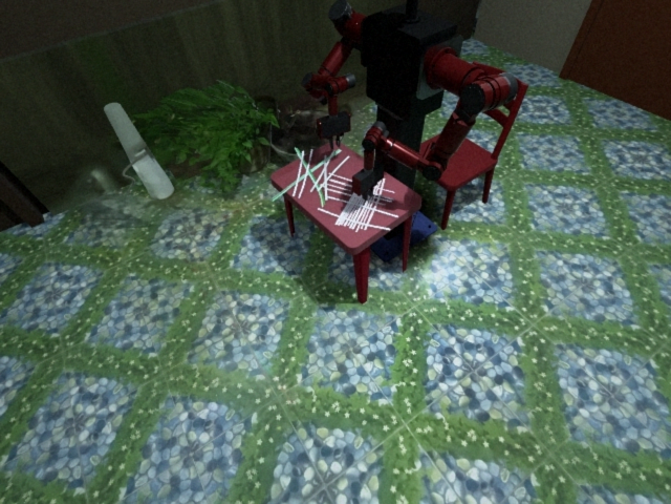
The potted green plant at column 233, row 152 and the white pipe at column 132, row 141 are 0.57 m apart.
Ranking the surface at column 191, row 162 and the surface at column 307, row 88 by depth, the farther comes out as the surface at column 191, row 162.
The camera sees the white pipe at column 132, row 141 at a depth of 2.09 m.
From the look of it, the potted green plant at column 233, row 152 is 2.22 m from the camera.
